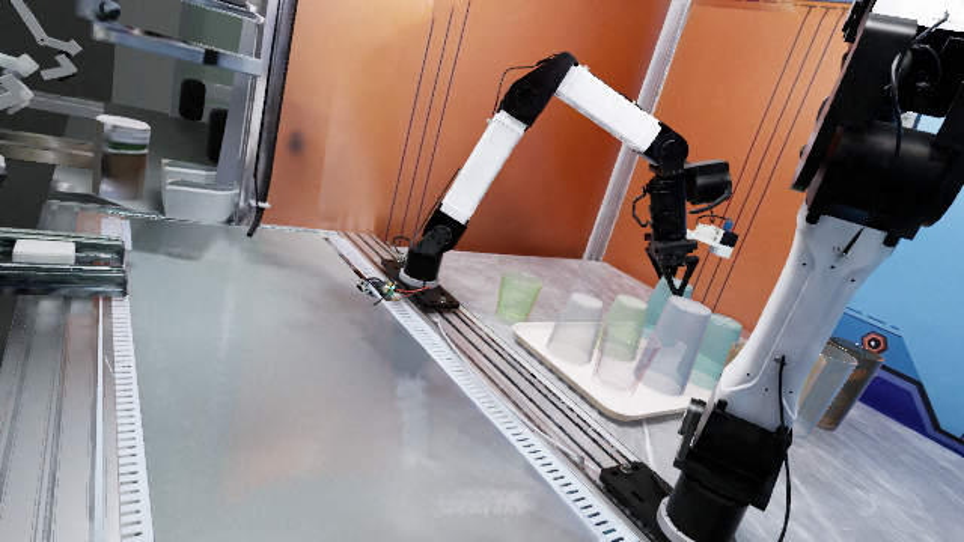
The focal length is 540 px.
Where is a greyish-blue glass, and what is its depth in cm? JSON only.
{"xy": [666, 378], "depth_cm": 82.9}
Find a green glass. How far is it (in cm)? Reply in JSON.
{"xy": [523, 298], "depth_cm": 92.4}
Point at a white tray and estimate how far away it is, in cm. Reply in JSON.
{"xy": [652, 404], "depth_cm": 79.4}
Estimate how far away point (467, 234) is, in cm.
140.1
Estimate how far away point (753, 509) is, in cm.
61.8
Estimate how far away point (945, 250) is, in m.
1.006
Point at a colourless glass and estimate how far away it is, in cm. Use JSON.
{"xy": [621, 353], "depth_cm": 75.8}
